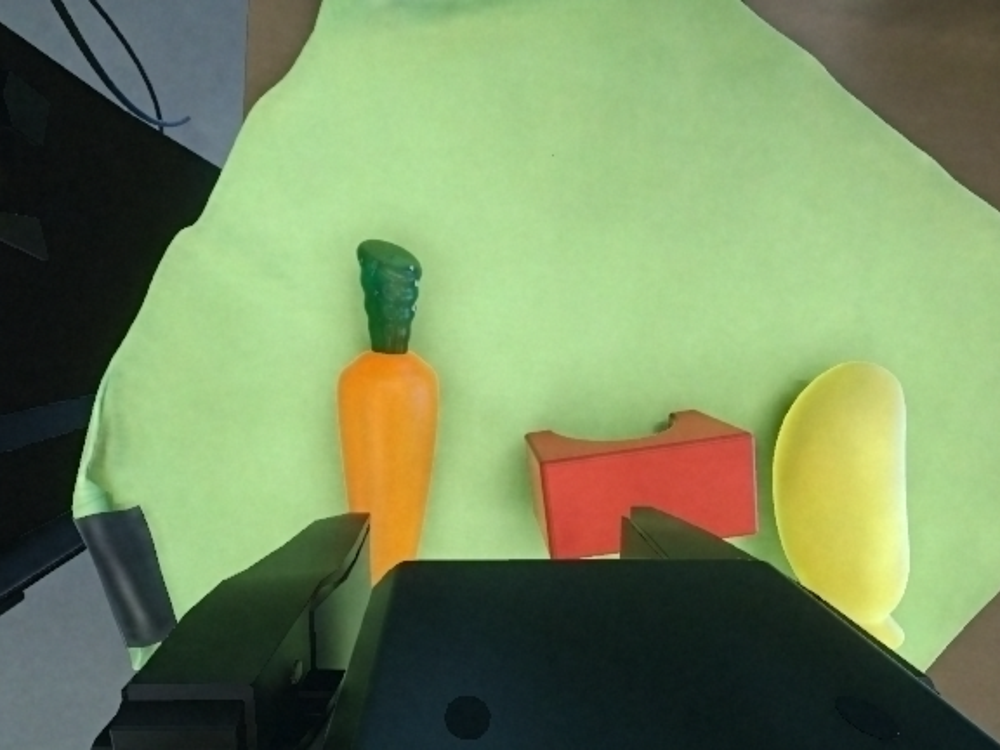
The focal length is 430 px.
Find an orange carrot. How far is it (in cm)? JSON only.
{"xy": [386, 379], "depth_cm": 11.5}
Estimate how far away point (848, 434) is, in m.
0.122
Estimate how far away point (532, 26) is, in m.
0.127
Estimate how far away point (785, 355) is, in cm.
14.3
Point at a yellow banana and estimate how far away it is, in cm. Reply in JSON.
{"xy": [837, 434], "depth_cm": 12.3}
